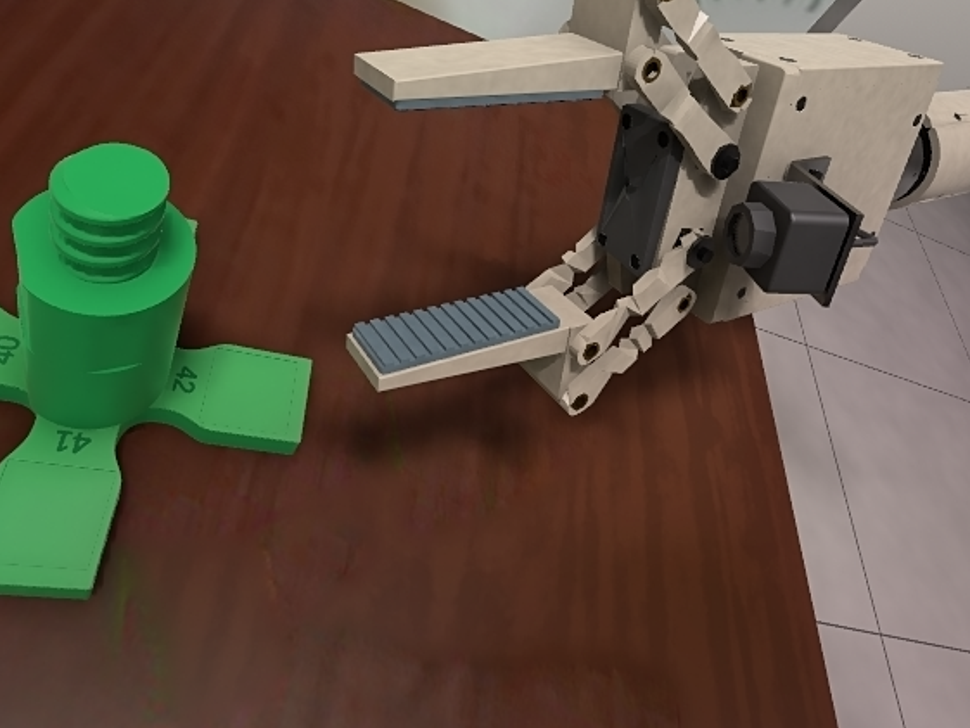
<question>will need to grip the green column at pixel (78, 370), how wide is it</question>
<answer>4.3 cm</answer>
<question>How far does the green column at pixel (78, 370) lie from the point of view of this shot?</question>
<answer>19.4 cm</answer>
